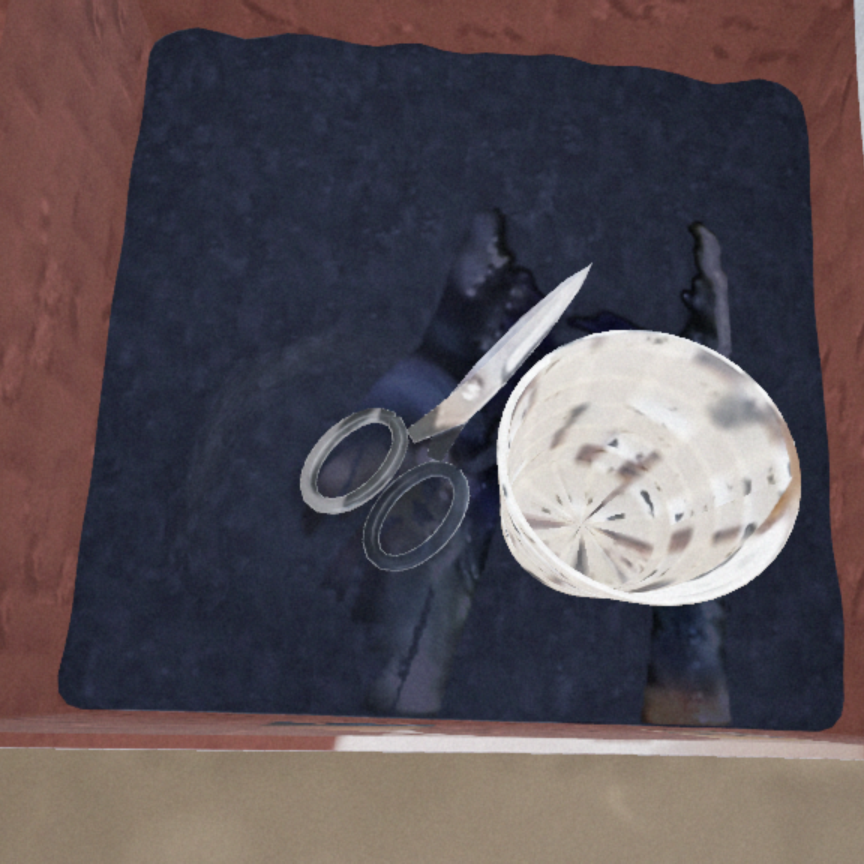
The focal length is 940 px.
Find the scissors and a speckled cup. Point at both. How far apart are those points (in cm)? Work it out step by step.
Scissors: pixel (506, 365), depth ~ 39.6 cm
Speckled cup: pixel (602, 465), depth ~ 44.6 cm
Offset across the image ~ 6.4 cm
Depth offset = 44.6 - 39.6 = 5.0 cm
Straight-line distance = sqrt(offset across the image**2 + depth offset**2) = sqrt(6.4**2 + 5.0**2) = 8.1 cm
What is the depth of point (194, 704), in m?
0.41
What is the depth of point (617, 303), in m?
0.47
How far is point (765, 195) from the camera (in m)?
0.50
